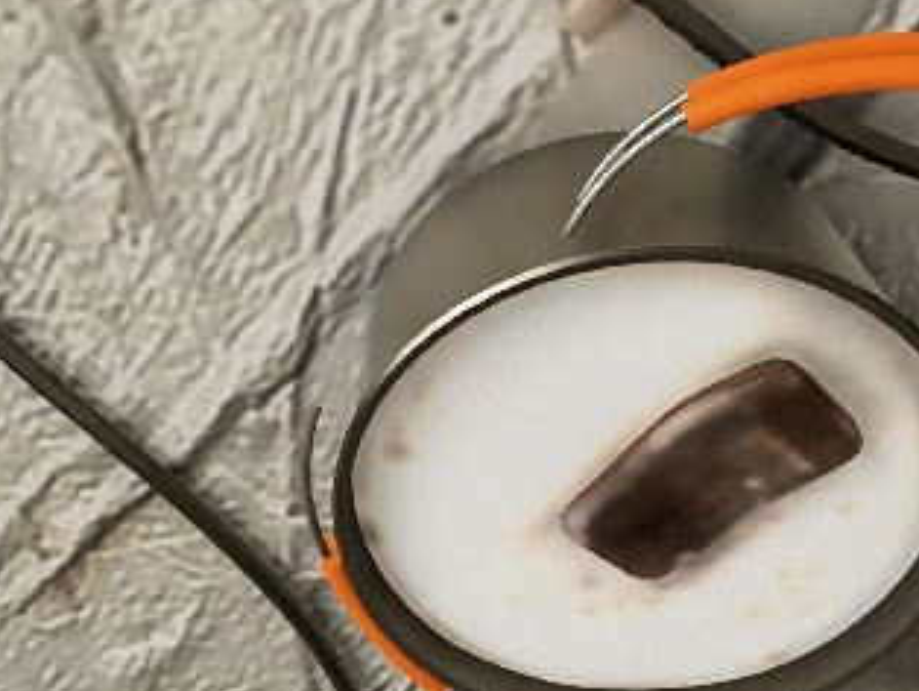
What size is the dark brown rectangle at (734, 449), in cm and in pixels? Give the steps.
Actual size ~ 5.8 cm
Edges: (583, 544), (827, 392)
Size in the image = sqrt((827 - 583)**2 + (544 - 392)**2) = 287 px
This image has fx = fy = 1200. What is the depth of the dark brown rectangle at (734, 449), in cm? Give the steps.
Distance = focal length * actual size / size in the image = 1200 * 5.8 / 287 = 24.3 cm
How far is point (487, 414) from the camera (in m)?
0.239
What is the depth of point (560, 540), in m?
0.254
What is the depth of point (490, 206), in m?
0.253
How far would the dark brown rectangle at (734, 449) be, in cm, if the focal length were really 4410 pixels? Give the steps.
Distance = focal length * actual size / size in the image = 4410 * 5.8 / 287 = 89.1 cm
